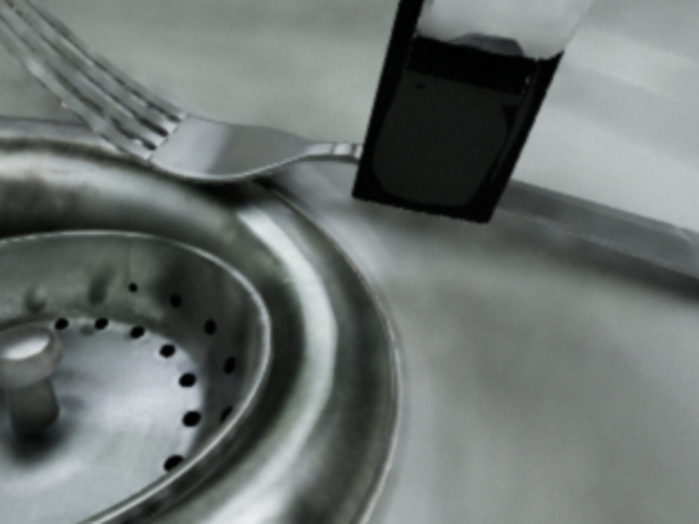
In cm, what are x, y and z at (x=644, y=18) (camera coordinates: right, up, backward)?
(11.2, 9.9, -24.0)

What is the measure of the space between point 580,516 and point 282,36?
7.43 inches

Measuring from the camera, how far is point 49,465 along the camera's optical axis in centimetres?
7.0

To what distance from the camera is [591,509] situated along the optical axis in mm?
61

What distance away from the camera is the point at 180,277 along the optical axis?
0.333 feet

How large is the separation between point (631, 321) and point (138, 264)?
9.1 cm

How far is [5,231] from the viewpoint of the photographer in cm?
10.1

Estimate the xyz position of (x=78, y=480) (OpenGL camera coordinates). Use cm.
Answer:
(-4.1, -3.3, -6.9)

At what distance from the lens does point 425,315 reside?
0.280 ft

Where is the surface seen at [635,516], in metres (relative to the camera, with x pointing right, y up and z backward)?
(0.028, -0.026, -0.061)

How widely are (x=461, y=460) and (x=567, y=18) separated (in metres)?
0.049

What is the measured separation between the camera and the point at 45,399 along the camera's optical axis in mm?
73

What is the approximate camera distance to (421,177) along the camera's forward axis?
83 millimetres

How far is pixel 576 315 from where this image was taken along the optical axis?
93 mm

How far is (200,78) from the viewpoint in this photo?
139 mm
